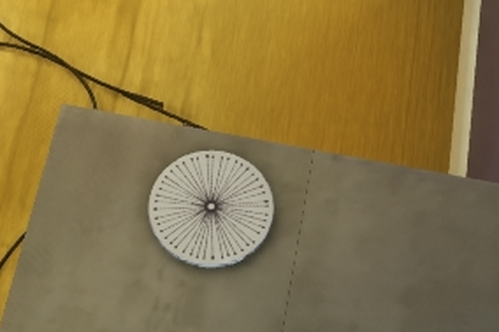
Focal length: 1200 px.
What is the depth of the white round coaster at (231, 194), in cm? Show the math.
Real size ≈ 10.4 cm
Opposite edges: (149, 209), (274, 209)
Size in pixels = 274 - 149 = 125 px
Distance = focal length × real size / size in pixels = 1200 × 10.4 / 125 = 99.8 cm
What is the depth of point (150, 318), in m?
0.96
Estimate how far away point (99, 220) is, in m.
1.00
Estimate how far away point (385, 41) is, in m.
1.96
